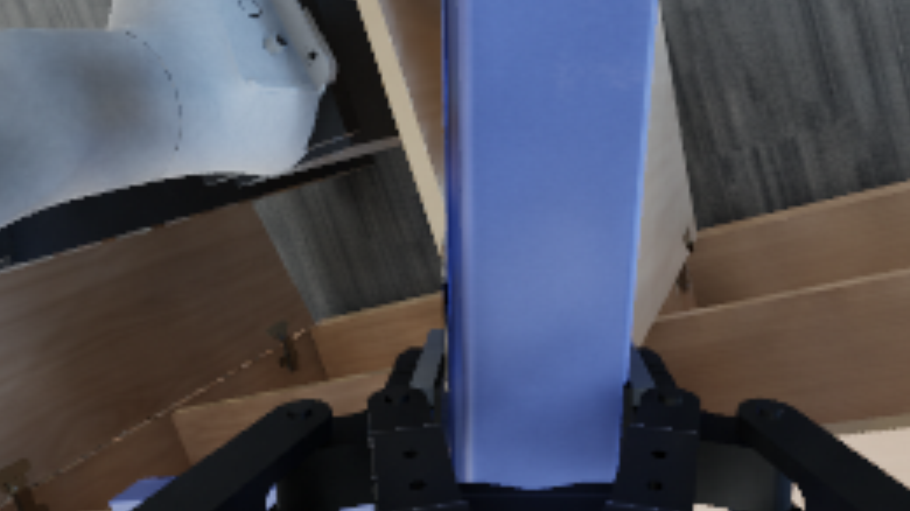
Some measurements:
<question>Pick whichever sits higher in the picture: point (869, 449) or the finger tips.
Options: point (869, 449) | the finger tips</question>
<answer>the finger tips</answer>
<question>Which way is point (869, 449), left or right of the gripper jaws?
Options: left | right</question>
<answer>right</answer>
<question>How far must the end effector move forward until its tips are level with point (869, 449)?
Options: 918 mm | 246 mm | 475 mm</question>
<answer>246 mm</answer>
